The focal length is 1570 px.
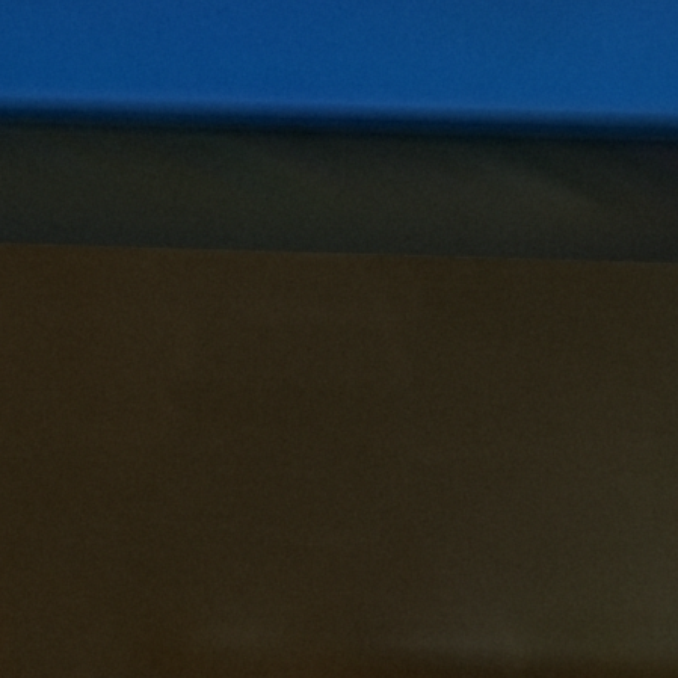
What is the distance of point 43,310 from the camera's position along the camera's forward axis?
977 mm

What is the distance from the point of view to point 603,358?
3.151 feet

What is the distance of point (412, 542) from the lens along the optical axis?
36.11 inches

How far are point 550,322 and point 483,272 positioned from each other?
0.05 m

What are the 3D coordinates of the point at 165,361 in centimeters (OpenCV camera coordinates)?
(-10.6, 1.4, 96.3)

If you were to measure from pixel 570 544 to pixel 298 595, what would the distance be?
16.2cm

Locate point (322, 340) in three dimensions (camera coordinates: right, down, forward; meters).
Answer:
(-0.010, 0.001, 0.967)

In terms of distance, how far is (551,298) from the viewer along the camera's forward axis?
0.98 meters

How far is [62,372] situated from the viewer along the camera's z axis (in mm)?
961

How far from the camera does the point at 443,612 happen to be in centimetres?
90.1

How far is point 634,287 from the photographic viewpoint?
0.98m

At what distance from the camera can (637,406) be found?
3.111 ft

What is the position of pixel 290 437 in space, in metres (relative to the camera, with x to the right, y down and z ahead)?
(-0.029, 0.059, 0.943)

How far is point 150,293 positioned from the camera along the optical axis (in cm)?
98.0
